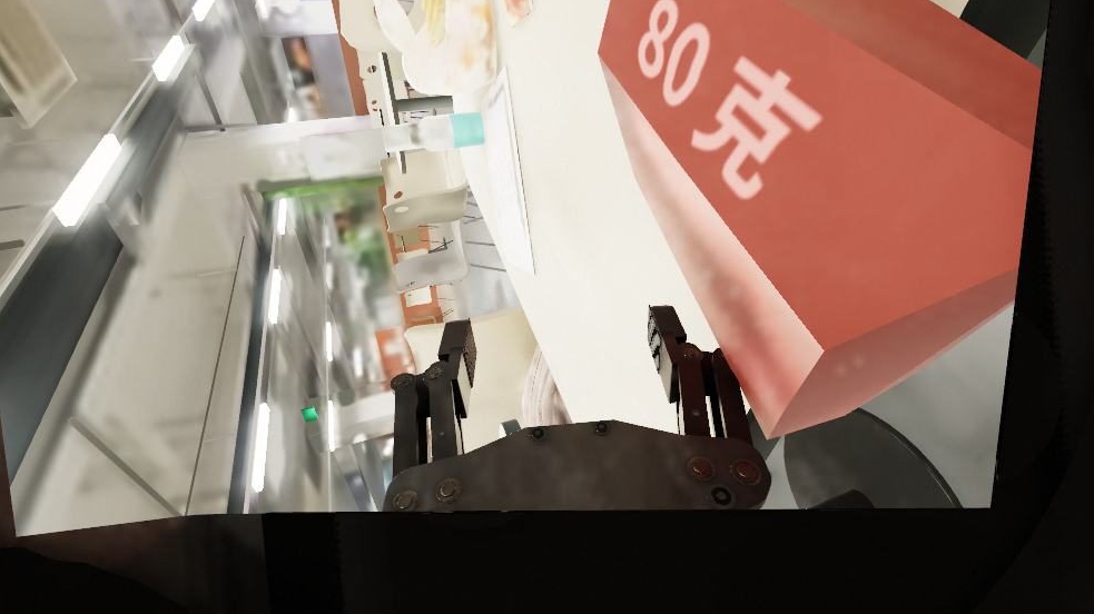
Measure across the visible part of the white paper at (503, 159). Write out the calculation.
Real size ≈ 17.6 cm
Opposite edges: (493, 82), (518, 267)
Size in the image = √((518 − 493)² + (267 − 82)²) = 187 px
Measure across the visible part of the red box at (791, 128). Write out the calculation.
Real size ≈ 8.6 cm
Opposite edges: (646, 201), (982, 33)
Size in the image = √((982 − 646)² + (201 − 33)²) = 376 px
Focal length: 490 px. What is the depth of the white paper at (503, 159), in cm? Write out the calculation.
Depth = focal length × real size / size in the image = 490 × 17.6 / 187 = 46.1 cm
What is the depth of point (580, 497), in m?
0.112
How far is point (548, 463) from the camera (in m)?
0.120
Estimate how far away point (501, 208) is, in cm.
50.9
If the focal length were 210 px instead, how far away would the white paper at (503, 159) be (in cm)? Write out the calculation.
Depth = focal length × real size / size in the image = 210 × 17.6 / 187 = 19.8 cm
